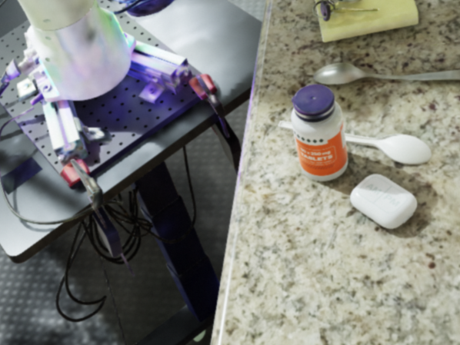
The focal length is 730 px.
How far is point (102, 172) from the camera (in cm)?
119.2
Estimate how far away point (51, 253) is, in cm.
206.9
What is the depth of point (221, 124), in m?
1.222
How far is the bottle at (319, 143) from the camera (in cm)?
73.0
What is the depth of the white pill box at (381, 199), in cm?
70.6
